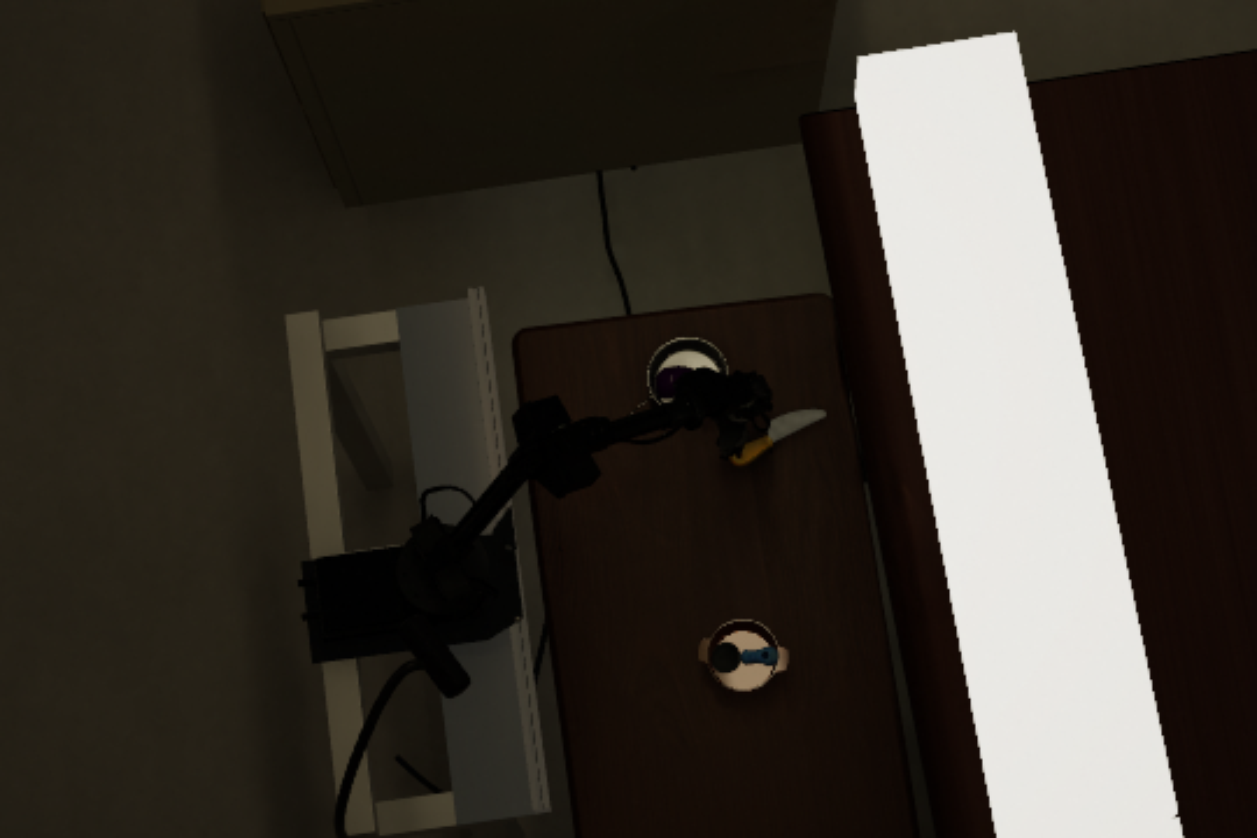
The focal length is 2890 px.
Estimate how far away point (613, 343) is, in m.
3.485
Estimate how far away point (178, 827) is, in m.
4.039
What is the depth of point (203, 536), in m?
4.148
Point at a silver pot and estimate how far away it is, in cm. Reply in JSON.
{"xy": [669, 352], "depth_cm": 347.6}
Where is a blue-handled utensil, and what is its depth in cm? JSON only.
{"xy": [729, 655], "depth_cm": 337.6}
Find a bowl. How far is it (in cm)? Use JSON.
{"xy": [760, 634], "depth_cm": 338.3}
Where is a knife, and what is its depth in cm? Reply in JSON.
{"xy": [780, 429], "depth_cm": 344.4}
